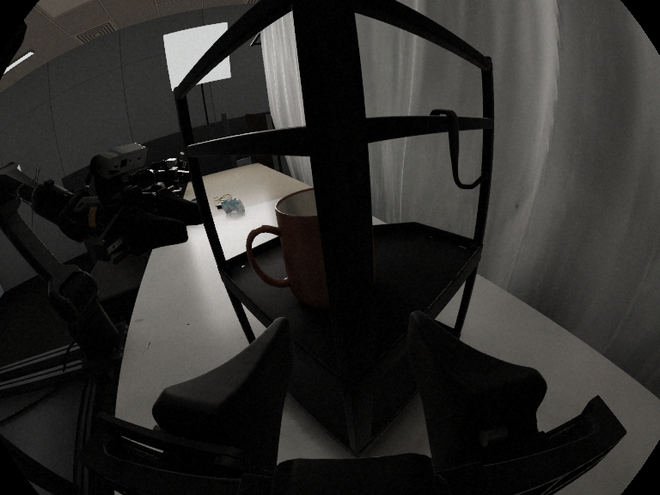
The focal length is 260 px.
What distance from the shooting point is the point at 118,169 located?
0.228 meters

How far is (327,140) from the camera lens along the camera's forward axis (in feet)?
0.270

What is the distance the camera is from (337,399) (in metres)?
0.298

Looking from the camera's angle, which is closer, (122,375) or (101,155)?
(101,155)

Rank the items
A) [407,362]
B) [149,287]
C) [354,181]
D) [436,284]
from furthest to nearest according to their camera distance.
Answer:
1. [149,287]
2. [407,362]
3. [436,284]
4. [354,181]

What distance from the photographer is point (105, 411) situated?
2.859 ft

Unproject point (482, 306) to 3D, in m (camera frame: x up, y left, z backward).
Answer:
(-0.108, -0.281, -0.421)

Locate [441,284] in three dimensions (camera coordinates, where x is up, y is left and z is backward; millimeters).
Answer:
(-36, -109, -241)

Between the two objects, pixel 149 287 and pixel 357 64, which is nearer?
pixel 357 64

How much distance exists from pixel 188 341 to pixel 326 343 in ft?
1.178

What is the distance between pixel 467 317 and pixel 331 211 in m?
0.414

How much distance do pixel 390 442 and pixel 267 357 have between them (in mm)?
268

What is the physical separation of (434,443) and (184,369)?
0.430 meters

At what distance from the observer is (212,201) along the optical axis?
125.3cm

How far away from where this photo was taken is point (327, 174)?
0.088 m

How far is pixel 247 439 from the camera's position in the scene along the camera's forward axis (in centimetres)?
5.5

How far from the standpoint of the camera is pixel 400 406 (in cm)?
27.5

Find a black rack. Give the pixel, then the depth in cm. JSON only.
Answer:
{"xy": [333, 345], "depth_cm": 19.2}
